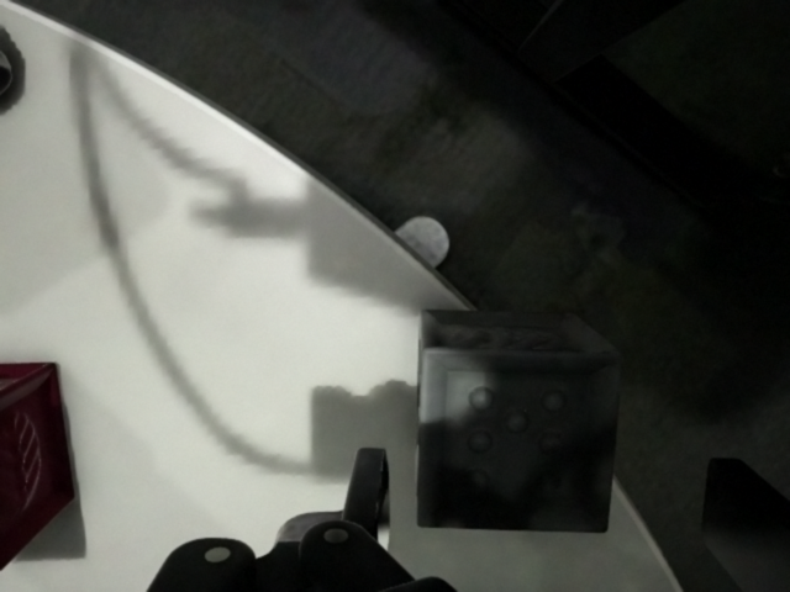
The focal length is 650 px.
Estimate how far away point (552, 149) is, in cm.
93.5
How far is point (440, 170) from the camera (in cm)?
94.5
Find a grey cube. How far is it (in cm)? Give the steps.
Position in the image: (495, 391)
Edge pixels: (416, 418), (617, 423)
Span in pixels = sqrt((617 - 416)^2 + (423 - 418)^2) = 201 px
Real span: about 5.5 cm
Depth = focal length * real span / span in pixels = 650 * 5.5 / 201 = 17.8 cm
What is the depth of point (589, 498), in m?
0.186
